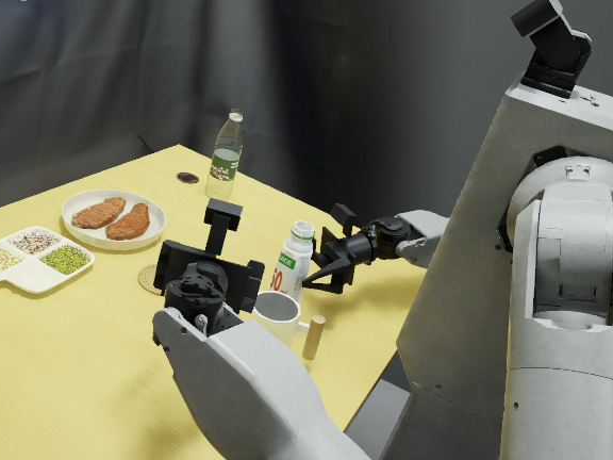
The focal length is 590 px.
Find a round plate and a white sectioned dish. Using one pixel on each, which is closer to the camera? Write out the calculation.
Round plate: pixel (79, 199), depth: about 126.1 cm
White sectioned dish: pixel (22, 272), depth: about 103.7 cm
Depths: 103.7 < 126.1
Answer: white sectioned dish
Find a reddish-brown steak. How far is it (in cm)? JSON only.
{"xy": [118, 229], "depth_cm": 119.9}
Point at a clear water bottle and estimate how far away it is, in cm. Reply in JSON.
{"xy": [220, 180], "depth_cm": 139.9}
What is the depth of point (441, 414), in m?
0.93
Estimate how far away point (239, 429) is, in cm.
54.6
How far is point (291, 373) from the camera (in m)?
0.58
